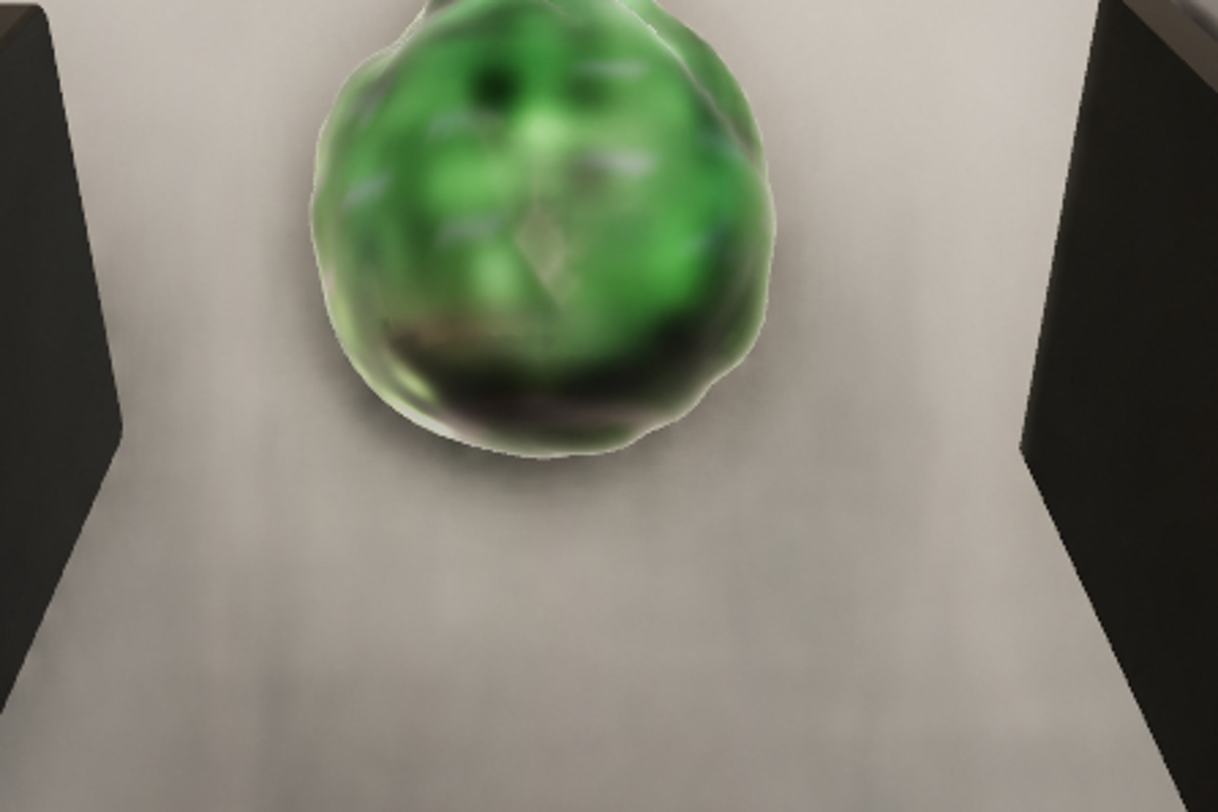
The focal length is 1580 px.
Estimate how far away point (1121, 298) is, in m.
0.067
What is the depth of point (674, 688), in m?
0.113
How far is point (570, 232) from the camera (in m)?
0.086
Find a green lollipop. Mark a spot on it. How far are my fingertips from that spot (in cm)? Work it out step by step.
Where the fingertips would meet: pixel (564, 228), depth ≈ 7.6 cm
Green lollipop: pixel (508, 249), depth ≈ 8.6 cm
Forward = object depth − fingertip depth = 8.6 − 7.6 = 1.0 cm
Right of the fingertips ≈ -0.3 cm
Down from the fingertips ≈ 0.0 cm
Straight-line distance = √(forward² + right² + down²) = √(1.0² + (-0.3)² + 0.0²) = 1.0 cm
